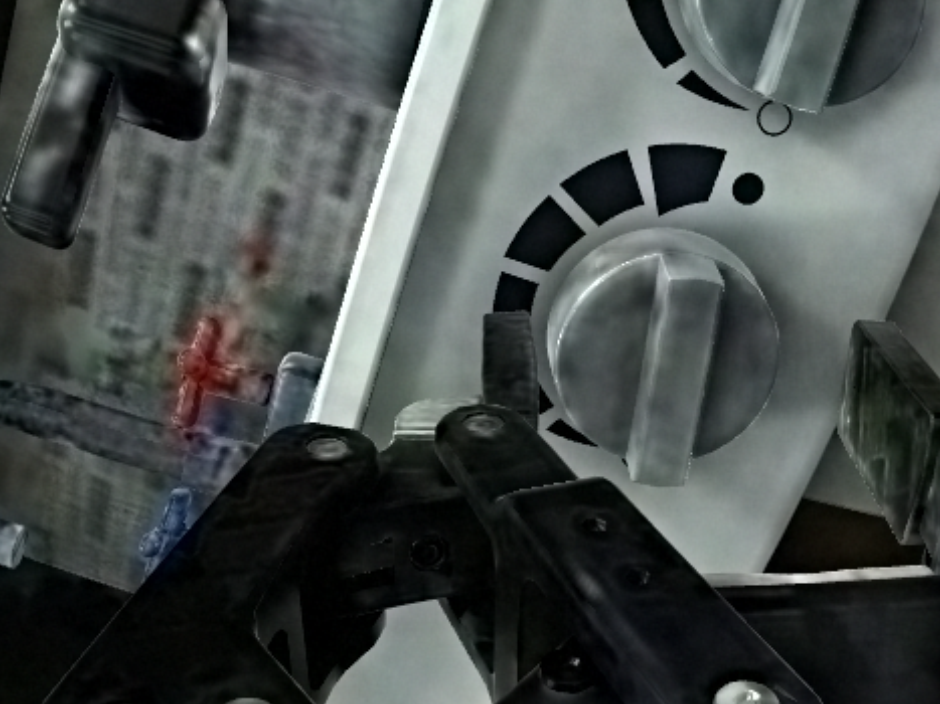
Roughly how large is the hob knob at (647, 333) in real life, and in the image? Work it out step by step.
Physical span: about 4.3 cm
Edge pixels: (577, 263), (744, 430)
Apparent span = sqrt((744 - 577)^2 + (430 - 263)^2) = 236 px
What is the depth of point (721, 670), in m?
0.076
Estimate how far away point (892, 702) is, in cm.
8.0
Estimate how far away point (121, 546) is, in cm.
51.6
